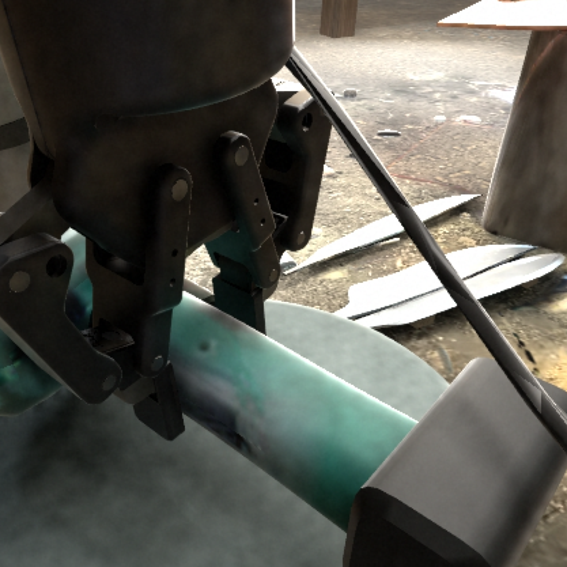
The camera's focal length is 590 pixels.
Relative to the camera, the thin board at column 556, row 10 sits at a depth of 77.7 centimeters.
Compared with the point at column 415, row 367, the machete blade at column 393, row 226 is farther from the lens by 56.4 centimeters.
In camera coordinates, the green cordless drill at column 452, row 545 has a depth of 13.6 centimeters.
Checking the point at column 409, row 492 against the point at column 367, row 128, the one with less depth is the point at column 409, row 492.
